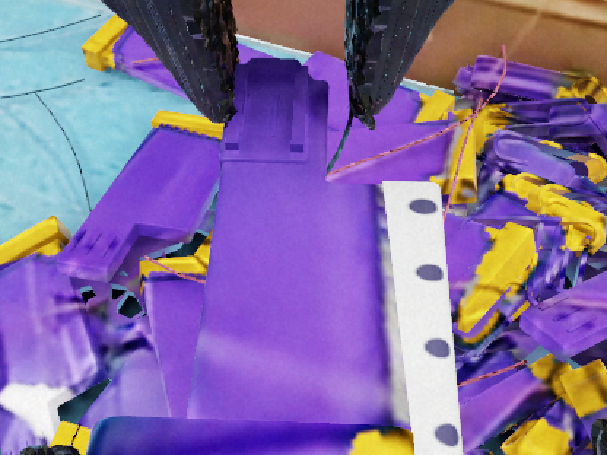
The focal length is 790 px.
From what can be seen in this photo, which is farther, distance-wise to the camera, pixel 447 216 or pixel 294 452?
pixel 447 216

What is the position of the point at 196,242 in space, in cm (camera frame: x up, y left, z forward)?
(-0.5, 3.6, 26.6)

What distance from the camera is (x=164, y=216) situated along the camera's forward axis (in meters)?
0.244

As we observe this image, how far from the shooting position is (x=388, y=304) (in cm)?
10.4

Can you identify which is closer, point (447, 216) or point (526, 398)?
point (526, 398)

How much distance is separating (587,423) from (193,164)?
147 mm

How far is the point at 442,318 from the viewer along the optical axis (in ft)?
0.337

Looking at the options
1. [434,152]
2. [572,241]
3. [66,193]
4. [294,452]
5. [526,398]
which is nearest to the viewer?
[294,452]

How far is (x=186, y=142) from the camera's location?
0.276m

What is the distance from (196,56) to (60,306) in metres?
0.149

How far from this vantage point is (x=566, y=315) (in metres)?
0.204

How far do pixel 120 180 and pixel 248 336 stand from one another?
0.552 feet

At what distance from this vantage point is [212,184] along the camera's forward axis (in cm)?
25.8

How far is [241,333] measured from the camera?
0.102 meters

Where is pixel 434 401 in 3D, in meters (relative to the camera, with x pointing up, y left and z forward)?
(-0.021, -0.016, 0.095)

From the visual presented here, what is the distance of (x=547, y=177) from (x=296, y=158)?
0.156 meters

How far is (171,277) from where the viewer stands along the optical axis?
0.771ft
